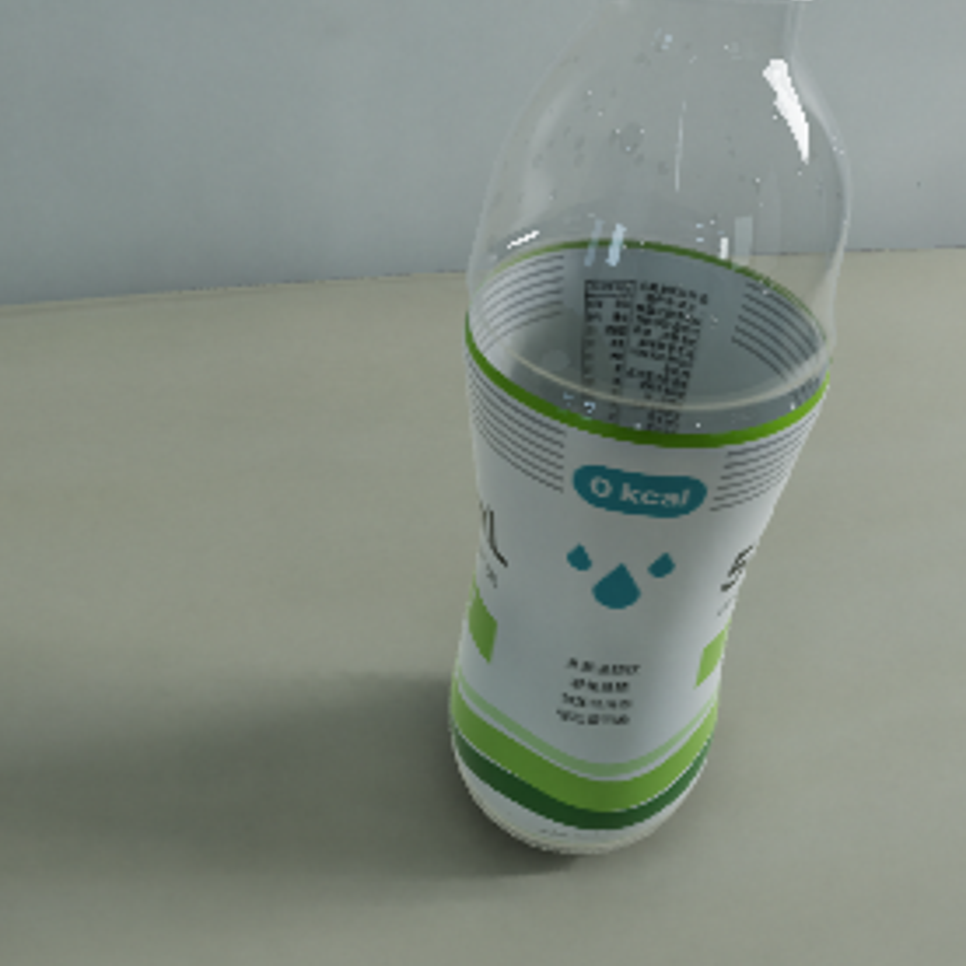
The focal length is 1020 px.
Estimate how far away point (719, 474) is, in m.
0.165
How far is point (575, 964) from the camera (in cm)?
21.2
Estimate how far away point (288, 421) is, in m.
0.382
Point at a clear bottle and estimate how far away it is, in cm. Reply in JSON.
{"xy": [586, 439], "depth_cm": 16.2}
